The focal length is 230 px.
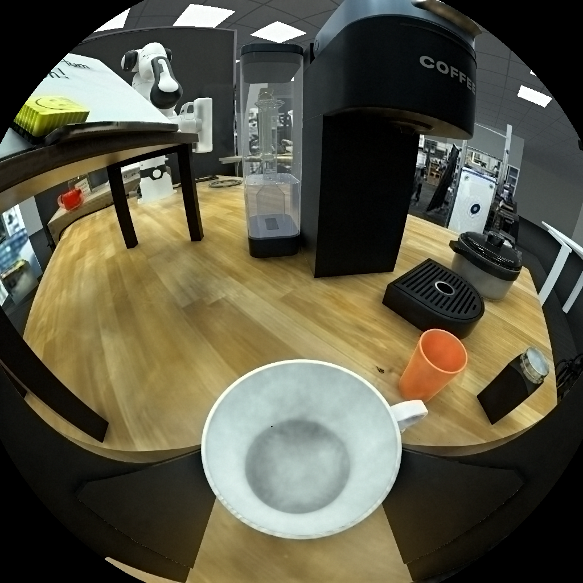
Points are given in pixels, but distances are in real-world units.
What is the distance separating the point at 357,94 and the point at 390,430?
194 mm

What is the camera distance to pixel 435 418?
0.14 meters

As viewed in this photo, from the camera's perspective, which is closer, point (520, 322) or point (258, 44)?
point (258, 44)

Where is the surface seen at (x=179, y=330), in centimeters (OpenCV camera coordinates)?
(-11.7, 4.1, 21.4)

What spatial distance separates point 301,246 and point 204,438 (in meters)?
0.31

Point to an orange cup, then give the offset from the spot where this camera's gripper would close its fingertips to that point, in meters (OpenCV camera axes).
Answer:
[429, 366], offset (0.087, -0.032, 0.026)

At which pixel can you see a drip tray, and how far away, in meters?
[439,286], 0.274 meters

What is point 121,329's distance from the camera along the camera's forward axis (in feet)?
0.68

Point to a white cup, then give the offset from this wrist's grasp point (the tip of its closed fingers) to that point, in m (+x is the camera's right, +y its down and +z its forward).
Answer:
(319, 437), offset (0.015, 0.013, 0.028)

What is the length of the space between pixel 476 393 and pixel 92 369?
38.2cm

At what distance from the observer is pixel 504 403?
10.8 centimetres

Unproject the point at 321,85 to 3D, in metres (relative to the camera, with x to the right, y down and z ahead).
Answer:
(0.029, -0.202, 0.154)

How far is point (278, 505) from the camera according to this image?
86 mm

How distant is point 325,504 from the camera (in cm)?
8.4

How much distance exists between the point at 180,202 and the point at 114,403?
692mm

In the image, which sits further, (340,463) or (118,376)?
(118,376)

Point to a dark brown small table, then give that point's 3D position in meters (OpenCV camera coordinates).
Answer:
[113,151], at (-0.147, -0.116, 0.118)

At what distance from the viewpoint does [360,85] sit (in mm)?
102

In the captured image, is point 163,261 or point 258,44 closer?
point 258,44

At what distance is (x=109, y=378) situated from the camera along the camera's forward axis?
0.510 feet

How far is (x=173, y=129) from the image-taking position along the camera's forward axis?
199 millimetres

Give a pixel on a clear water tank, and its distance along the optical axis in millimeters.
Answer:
(280, 212), 290 millimeters
